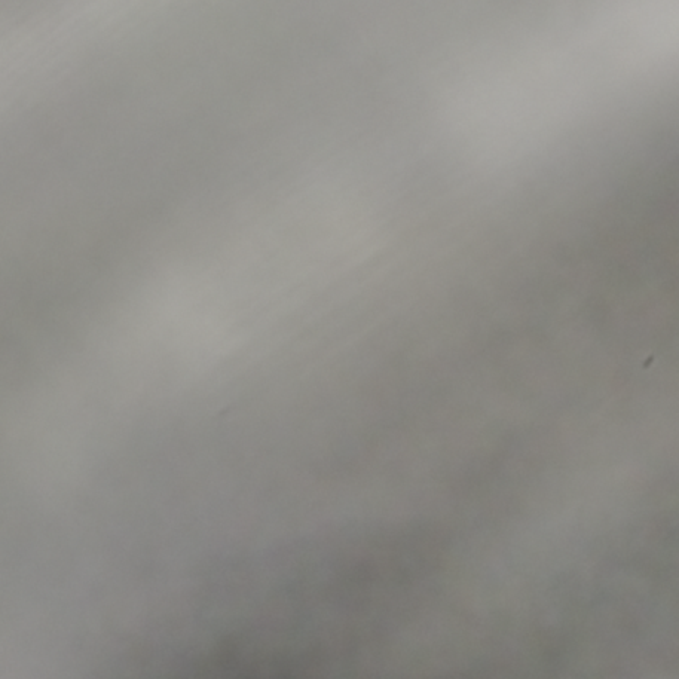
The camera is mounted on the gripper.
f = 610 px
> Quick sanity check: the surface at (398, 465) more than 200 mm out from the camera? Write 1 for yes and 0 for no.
0
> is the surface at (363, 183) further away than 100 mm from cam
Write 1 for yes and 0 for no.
1
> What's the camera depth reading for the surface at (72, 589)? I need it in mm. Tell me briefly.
The depth of the surface at (72, 589) is 147 mm.
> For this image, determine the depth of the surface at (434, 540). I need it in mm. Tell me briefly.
The distance between the lens and the surface at (434, 540) is 158 mm.
